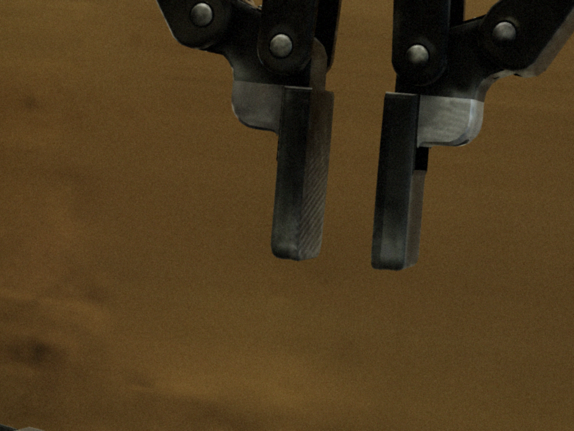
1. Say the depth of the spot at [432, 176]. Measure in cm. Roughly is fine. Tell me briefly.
The camera is 220 cm from the spot at [432, 176].
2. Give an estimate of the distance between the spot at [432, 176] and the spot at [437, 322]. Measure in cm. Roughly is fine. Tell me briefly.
Looks like 20 cm.
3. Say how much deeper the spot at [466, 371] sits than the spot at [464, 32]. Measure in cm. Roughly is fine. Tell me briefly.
Roughly 185 cm.
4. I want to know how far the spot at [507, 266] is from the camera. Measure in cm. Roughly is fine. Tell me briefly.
The camera is 216 cm from the spot at [507, 266].
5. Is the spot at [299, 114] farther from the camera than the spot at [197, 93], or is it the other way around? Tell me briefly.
The spot at [197, 93] is the more distant one.
